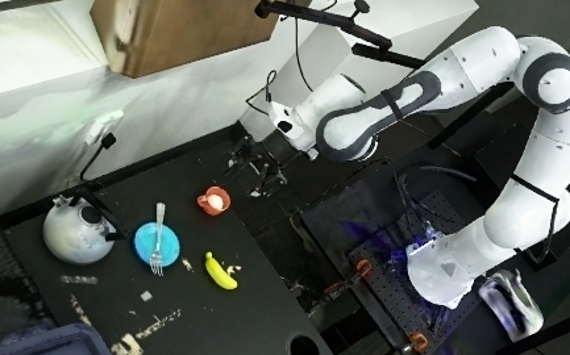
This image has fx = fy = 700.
Prompt: What depth would a depth sensor at the camera report for the yellow banana toy at (217,271)?
[1] 2.2 ft [2] 4.9 ft [3] 10.6 ft
Response: [2]

Prompt: Need depth of the red cup at (203,200) from the camera.
[1] 5.1 ft [2] 11.0 ft
Response: [1]

Prompt: distance from camera to the kettle at (74,225)?
[1] 2.5 ft [2] 4.3 ft
Response: [2]

Prompt: How far is pixel (271,216) beyond the blue plate at (141,243) as seen from the camera?
[1] 1.2 ft [2] 2.2 ft [3] 4.1 ft [4] 0.7 ft
Response: [3]

Prompt: Compare the depth of pixel (103,238) and pixel (394,325); which is closer to the camera?
[1] pixel (103,238) [2] pixel (394,325)
Response: [1]

Prompt: Please determine how far apart the red cup at (203,200) and the kettle at (74,225) are.
[1] 1.7 ft [2] 1.1 ft
Response: [2]

Prompt: Not the pixel distance, the real one: how far is the blue plate at (141,243) from pixel (394,325)?
[1] 2.1 ft [2] 3.6 ft [3] 1.2 ft
Response: [1]

